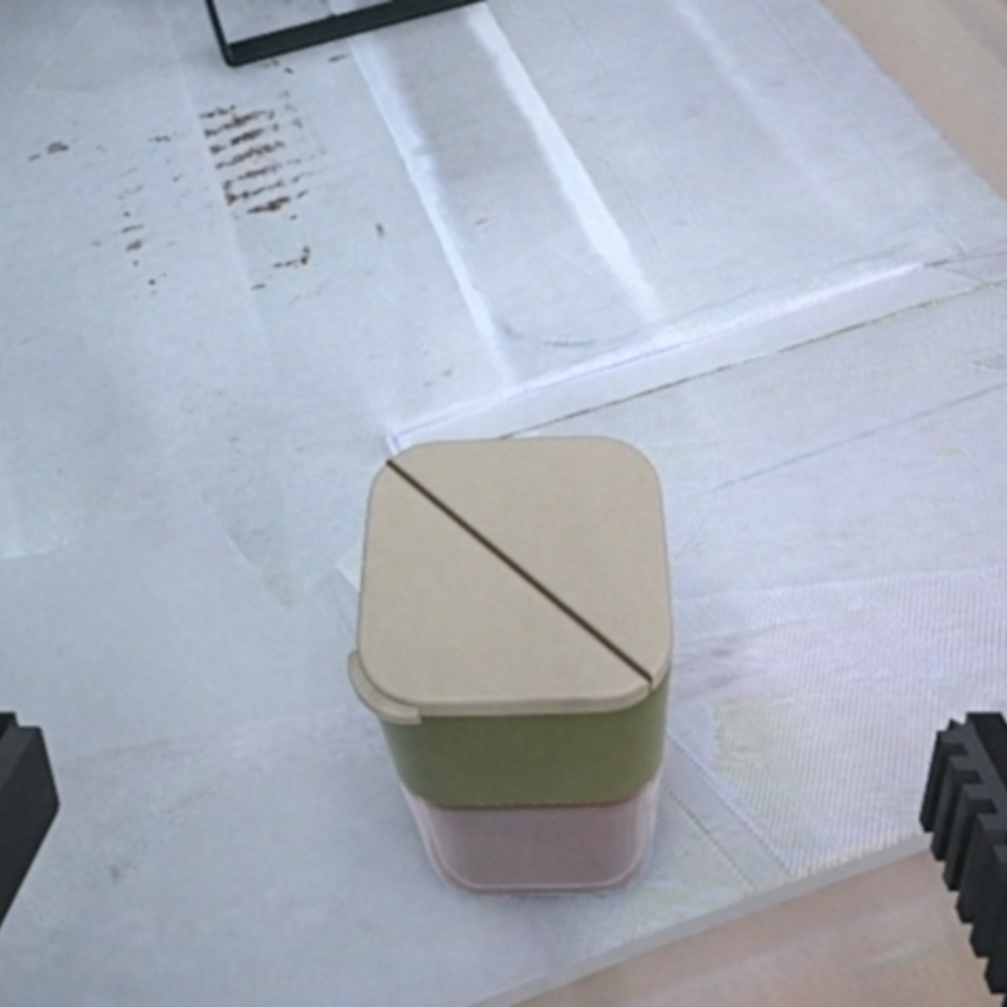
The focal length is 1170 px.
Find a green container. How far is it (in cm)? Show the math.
Position in the image: (517, 663)
Edges: (348, 667), (670, 667)
Size in pixels = 670 − 348 = 322 px
True size ≈ 5.9 cm
Depth = focal length × true size / size in pixels = 1170 × 5.9 / 322 = 21.4 cm
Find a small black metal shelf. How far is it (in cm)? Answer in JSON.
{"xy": [301, 34], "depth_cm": 52.3}
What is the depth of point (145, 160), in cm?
48.7
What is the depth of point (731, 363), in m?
0.410
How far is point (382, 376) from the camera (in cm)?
41.5
